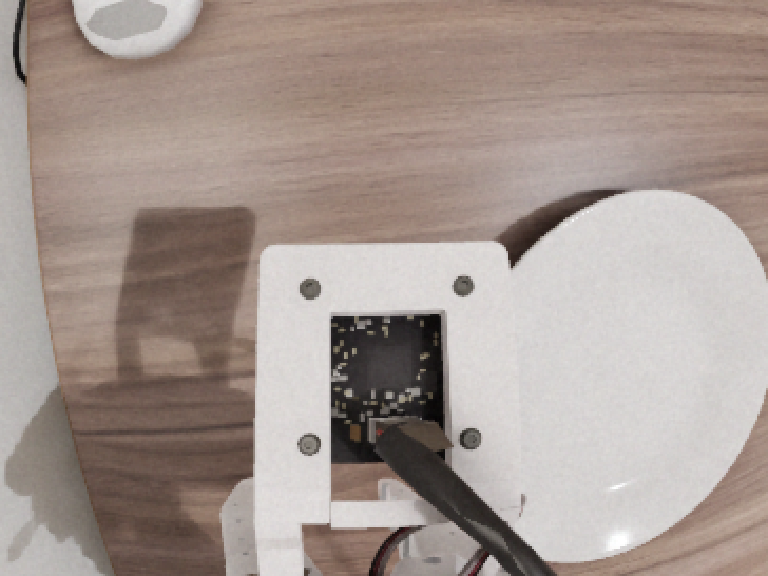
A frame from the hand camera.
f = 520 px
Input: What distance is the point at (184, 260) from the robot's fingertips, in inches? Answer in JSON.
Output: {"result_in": 4.0}
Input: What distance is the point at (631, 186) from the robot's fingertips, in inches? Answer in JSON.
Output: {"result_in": 6.7}
